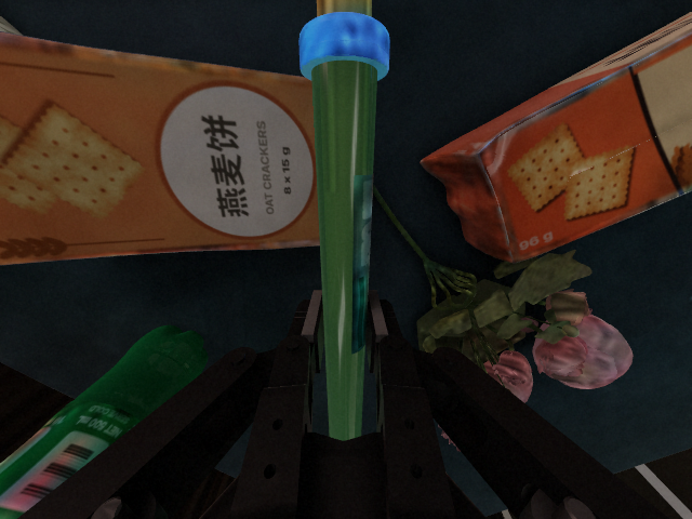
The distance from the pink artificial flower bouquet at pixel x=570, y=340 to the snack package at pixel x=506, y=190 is 125 millimetres.
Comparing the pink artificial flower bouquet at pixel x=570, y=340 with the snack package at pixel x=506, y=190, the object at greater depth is the pink artificial flower bouquet.
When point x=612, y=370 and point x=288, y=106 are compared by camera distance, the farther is point x=612, y=370.
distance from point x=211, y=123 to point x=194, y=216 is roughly 50 millimetres
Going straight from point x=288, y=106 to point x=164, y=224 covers 94 millimetres.
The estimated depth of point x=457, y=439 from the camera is 74 millimetres.
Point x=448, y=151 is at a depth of 144 millimetres.
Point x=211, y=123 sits 114 millimetres from the camera.
